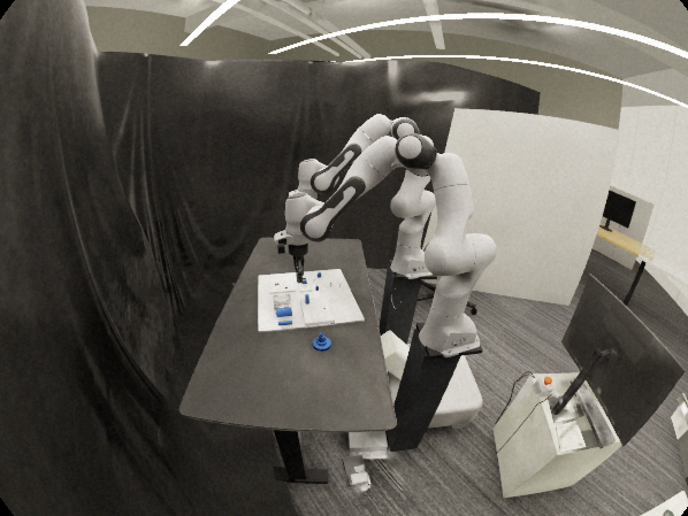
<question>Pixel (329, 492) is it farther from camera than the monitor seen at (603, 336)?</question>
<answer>Yes</answer>
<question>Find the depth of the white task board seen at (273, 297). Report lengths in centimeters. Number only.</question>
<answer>114.2</answer>
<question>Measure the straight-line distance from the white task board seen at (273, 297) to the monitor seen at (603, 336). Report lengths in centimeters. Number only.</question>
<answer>131.3</answer>
